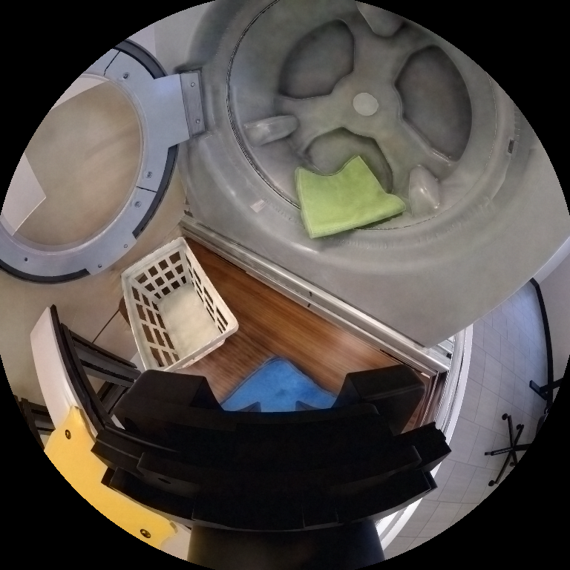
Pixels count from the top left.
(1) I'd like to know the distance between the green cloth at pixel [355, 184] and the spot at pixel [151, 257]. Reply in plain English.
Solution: Estimated: 264 mm.
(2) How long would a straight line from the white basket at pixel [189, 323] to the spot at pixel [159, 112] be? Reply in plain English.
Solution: Roughly 240 mm in a straight line.
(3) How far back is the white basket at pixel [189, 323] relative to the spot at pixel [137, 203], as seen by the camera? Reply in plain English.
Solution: Something like 76 mm.
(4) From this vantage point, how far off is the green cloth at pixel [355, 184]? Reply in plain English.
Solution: 206 mm.
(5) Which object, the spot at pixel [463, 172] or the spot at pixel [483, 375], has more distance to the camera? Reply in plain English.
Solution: The farther one is the spot at pixel [483, 375].
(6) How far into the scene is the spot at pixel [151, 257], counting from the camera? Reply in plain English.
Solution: Estimated at 216 mm.
